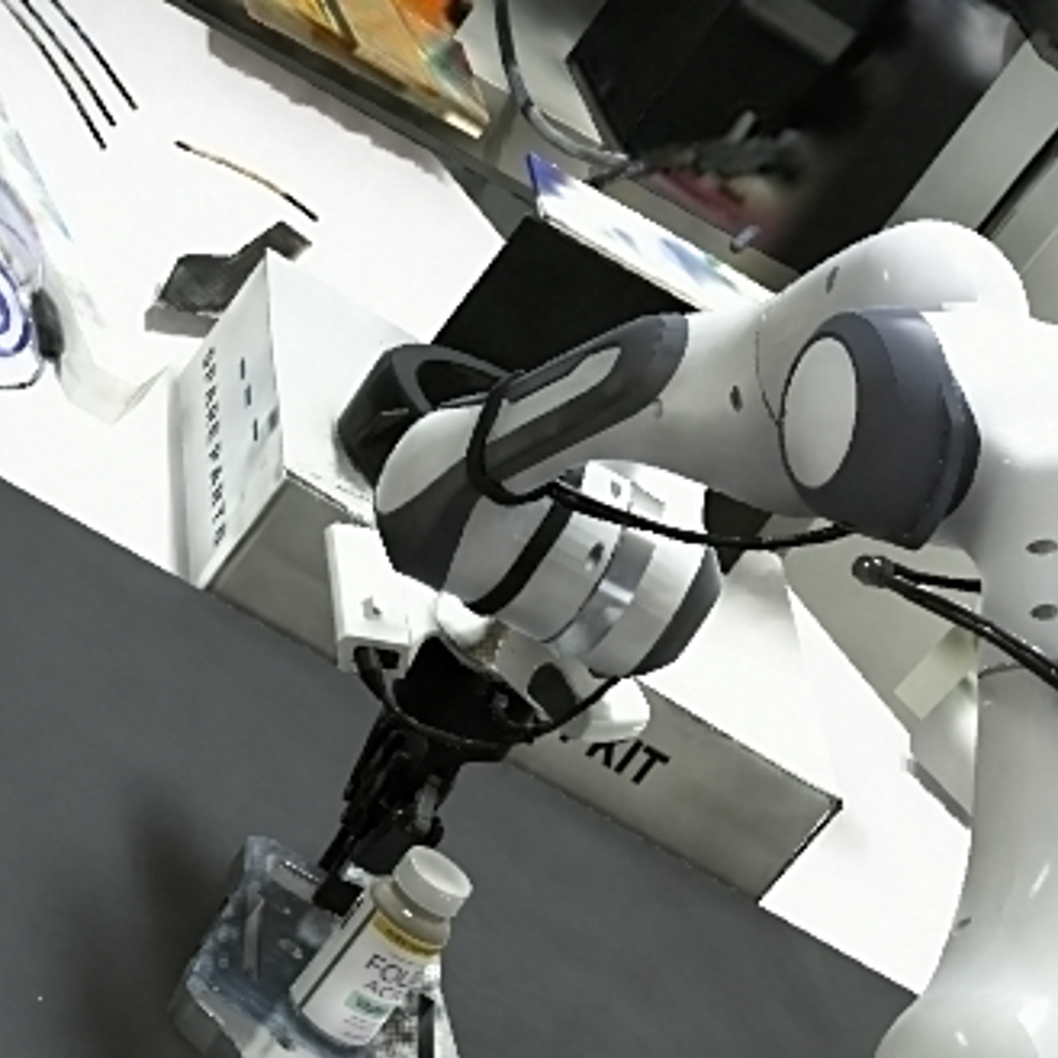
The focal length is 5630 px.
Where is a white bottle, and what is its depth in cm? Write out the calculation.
Location: (339, 998)
Endpoints: (316, 1031), (415, 903)
Span in pixels = √((415 - 316)² + (1031 - 903)²) = 162 px
Real span ≈ 8.9 cm
Distance = focal length × real span / span in pixels = 5630 × 8.9 / 162 = 309.3 cm
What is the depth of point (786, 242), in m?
4.506
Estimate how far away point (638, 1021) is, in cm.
328.4
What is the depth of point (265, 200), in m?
4.035
